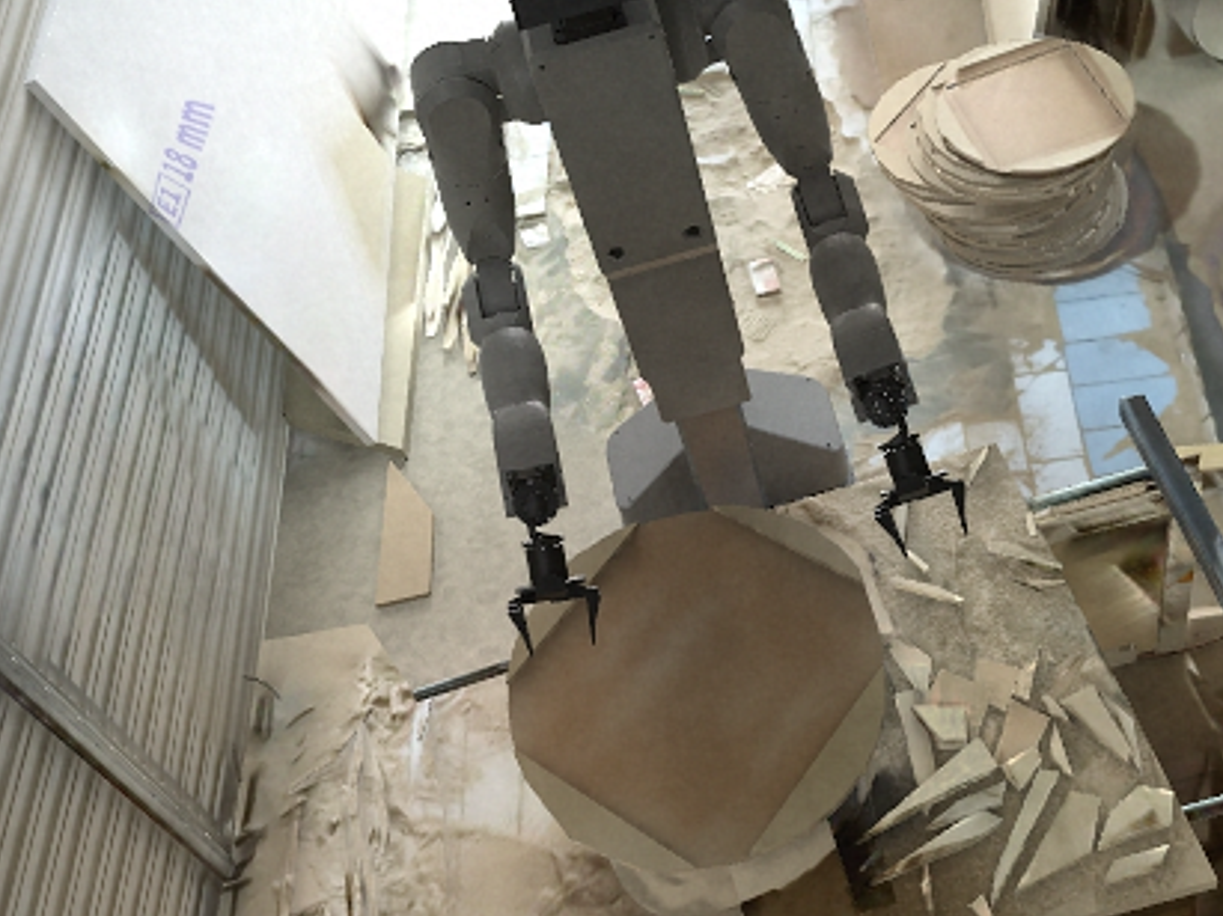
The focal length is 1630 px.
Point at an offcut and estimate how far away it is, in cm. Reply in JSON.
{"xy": [1031, 724], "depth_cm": 235.7}
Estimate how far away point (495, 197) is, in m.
2.45
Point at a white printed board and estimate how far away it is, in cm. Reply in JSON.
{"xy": [221, 200], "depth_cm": 357.9}
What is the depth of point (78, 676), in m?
2.91
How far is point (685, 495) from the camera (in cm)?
332.8
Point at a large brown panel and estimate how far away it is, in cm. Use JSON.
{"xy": [718, 715], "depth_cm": 246.3}
